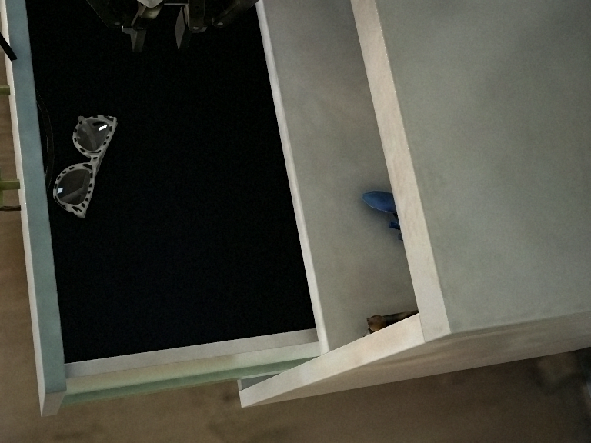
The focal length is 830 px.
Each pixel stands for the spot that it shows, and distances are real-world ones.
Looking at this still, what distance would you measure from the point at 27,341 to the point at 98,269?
16.5 centimetres

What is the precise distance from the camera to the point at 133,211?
93.0cm

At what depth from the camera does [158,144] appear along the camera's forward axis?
960mm

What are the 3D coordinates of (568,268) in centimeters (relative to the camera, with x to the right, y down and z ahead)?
(16.6, 2.8, 50.9)

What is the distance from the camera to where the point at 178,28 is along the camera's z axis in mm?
691

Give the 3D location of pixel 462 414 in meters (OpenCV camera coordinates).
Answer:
(0.226, 0.260, 1.125)

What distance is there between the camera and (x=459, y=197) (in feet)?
1.64

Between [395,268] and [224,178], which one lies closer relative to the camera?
[395,268]

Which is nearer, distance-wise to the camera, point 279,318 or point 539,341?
point 539,341

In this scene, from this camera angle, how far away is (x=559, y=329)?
61.1 cm

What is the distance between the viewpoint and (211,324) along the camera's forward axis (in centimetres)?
91.9

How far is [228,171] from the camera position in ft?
3.21

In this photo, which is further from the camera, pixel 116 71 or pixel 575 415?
pixel 575 415

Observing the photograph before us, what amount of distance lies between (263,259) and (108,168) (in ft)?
0.67

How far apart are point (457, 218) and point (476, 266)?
0.101 feet

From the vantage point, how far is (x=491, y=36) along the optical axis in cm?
54.3
